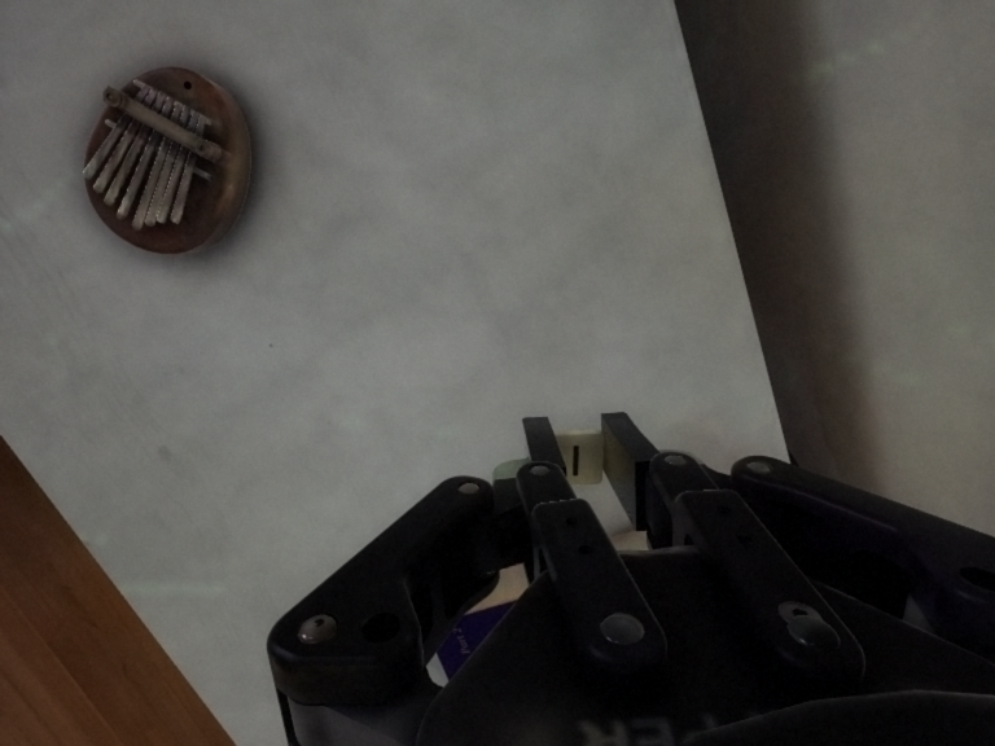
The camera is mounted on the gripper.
Tell the distance of the fingers tips to the brown kalimba. 18.0 cm
